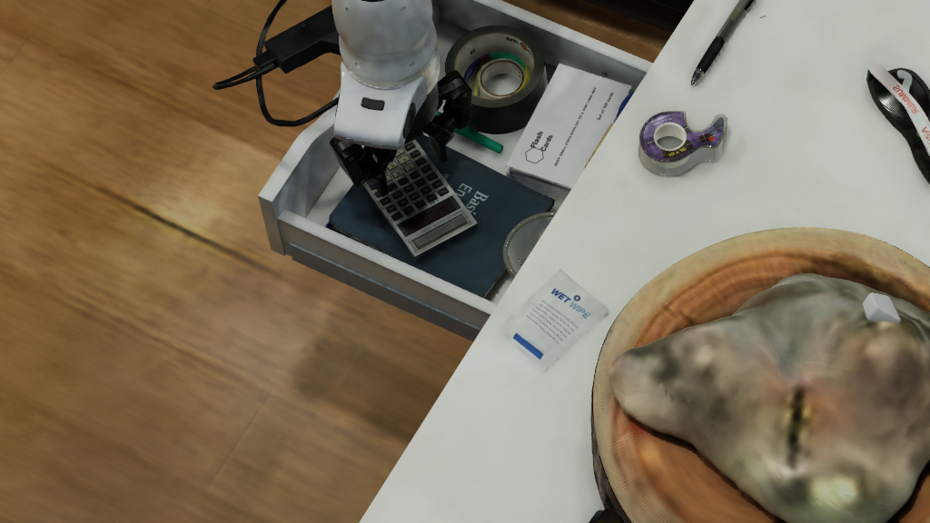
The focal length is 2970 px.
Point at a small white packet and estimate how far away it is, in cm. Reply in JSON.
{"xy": [561, 303], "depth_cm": 254.9}
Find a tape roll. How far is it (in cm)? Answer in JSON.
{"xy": [701, 147], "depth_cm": 259.3}
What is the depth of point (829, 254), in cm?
247.8
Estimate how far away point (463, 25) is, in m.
3.005
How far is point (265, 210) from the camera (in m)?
2.835
